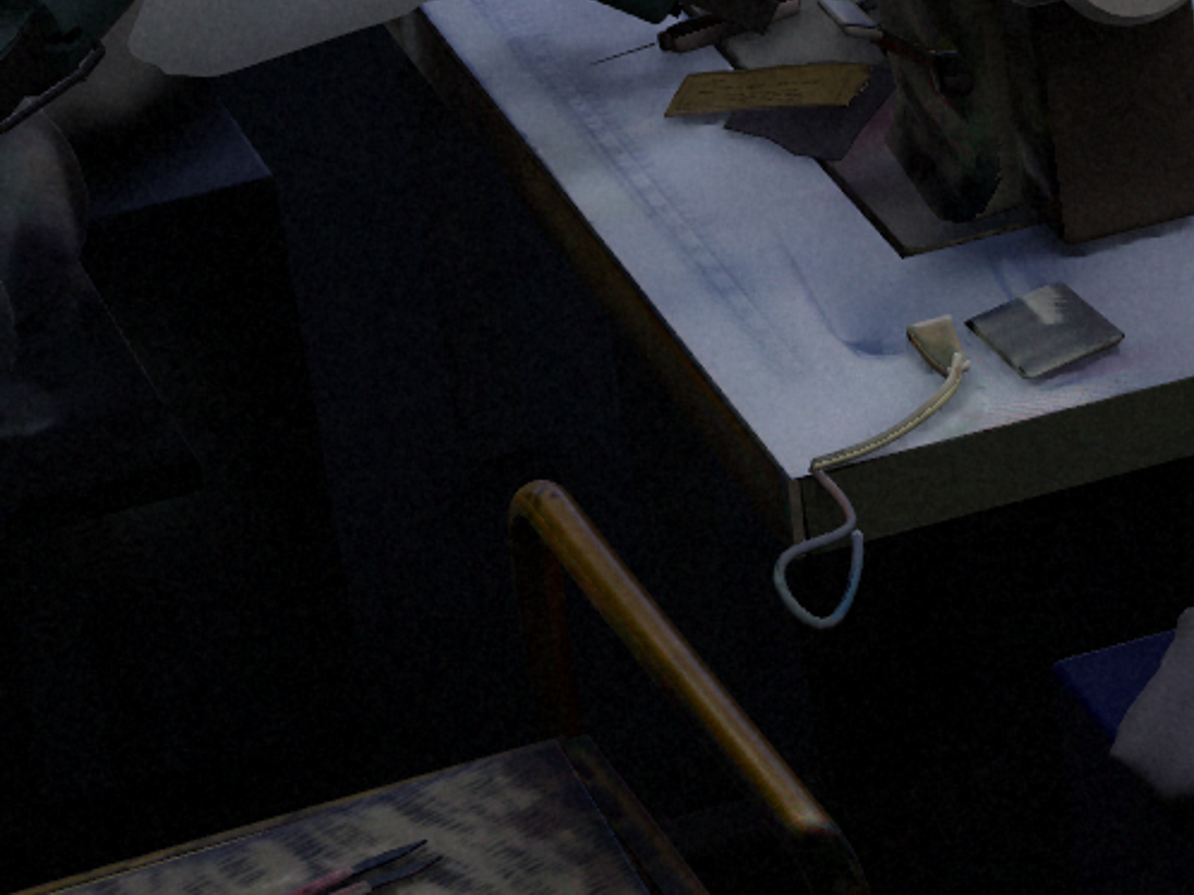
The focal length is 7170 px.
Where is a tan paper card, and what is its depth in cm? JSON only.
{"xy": [799, 89], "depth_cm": 333.8}
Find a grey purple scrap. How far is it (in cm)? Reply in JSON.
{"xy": [801, 137], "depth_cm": 329.1}
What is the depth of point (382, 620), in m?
4.560
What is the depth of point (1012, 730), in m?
3.289
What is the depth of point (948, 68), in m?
3.160
